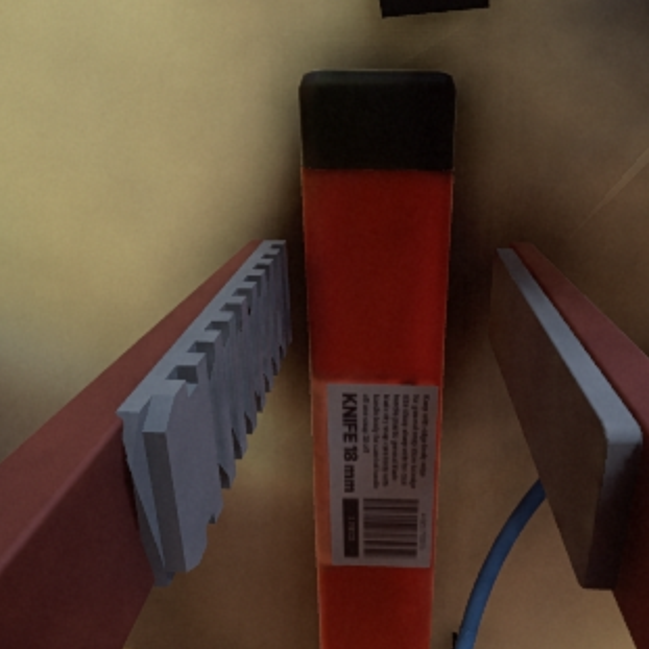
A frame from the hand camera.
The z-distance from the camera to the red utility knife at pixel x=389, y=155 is 0.058 metres.
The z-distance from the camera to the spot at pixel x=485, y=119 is 0.065 metres.
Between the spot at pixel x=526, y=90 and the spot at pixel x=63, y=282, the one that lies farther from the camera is the spot at pixel x=63, y=282.
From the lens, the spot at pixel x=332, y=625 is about 0.119 metres away.
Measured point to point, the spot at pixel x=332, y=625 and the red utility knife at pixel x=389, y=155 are 0.106 metres apart.
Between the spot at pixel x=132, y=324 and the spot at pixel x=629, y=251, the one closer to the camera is the spot at pixel x=629, y=251.
